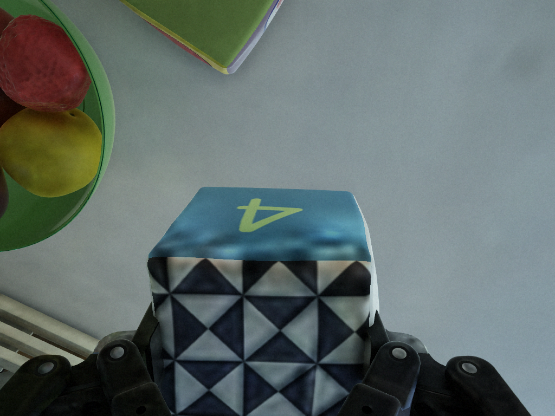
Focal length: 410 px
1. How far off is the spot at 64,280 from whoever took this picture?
approx. 33.6 cm
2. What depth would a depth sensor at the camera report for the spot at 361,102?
approx. 29.0 cm
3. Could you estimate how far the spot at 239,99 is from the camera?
approx. 28.7 cm
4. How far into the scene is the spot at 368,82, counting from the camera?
approx. 28.5 cm
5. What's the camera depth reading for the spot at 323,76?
approx. 28.3 cm
